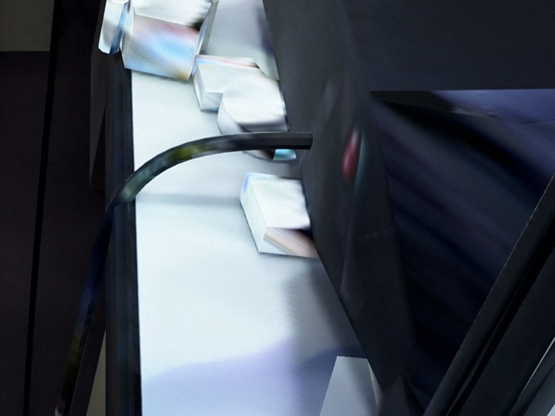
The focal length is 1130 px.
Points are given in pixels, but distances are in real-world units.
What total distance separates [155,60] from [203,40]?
0.094 feet

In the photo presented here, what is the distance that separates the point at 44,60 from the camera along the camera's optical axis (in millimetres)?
1845

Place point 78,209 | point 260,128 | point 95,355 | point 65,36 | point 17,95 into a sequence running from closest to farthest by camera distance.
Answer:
point 260,128, point 95,355, point 78,209, point 17,95, point 65,36

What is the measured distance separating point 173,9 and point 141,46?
0.70 inches

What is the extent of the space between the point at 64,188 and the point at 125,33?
1223 millimetres

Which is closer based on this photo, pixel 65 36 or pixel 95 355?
pixel 95 355

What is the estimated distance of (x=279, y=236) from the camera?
1.177 feet

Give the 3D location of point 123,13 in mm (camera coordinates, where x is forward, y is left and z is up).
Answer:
(416, 56, 72)

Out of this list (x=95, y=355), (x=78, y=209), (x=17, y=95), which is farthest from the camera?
(x=17, y=95)

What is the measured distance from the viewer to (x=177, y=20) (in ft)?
1.344

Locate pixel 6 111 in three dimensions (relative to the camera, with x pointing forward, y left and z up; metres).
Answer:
(1.718, 0.411, 0.146)

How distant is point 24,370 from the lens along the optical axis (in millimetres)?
1353

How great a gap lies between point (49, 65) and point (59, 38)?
3.160 feet

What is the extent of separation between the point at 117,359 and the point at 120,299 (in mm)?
23

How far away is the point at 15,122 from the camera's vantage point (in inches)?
67.08

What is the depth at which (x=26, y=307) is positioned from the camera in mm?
1430

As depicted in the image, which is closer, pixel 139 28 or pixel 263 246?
pixel 263 246

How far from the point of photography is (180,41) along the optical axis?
1.356 ft

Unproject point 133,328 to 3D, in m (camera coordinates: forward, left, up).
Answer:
(0.325, 0.041, -0.035)

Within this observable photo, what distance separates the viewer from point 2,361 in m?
1.355

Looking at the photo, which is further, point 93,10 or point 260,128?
point 93,10

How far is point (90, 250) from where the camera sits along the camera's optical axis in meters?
1.537

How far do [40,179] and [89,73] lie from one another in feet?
2.727
